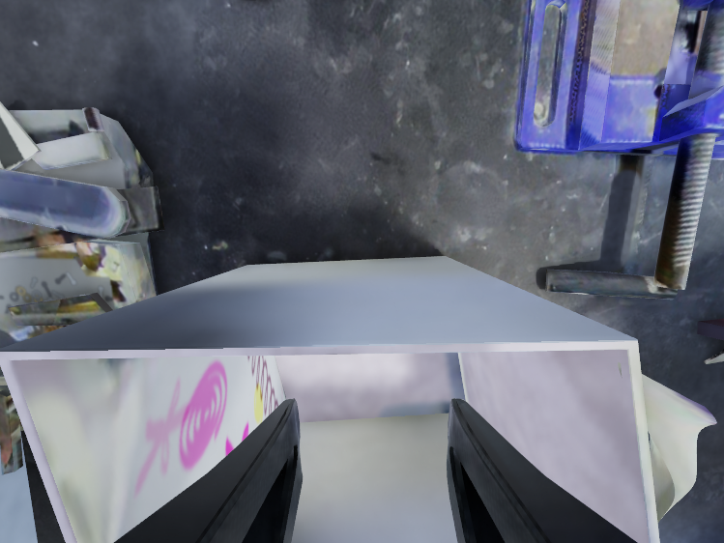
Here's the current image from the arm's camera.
Give the depth of the blue-purple rounded bar @ (17, 198) relative to the camera.
175 millimetres

I'd like the distance from the camera to the white block @ (76, 147).
178 millimetres

Range to the point at (101, 361)?
88 millimetres

How much distance separates the camera from the point at (620, 142)?
175 millimetres

Where along the depth axis is the point at (225, 398), counting from the camera?
146 millimetres

I need the depth offset of the point at (408, 463) relative to the point at (449, 272), please.
30 millimetres

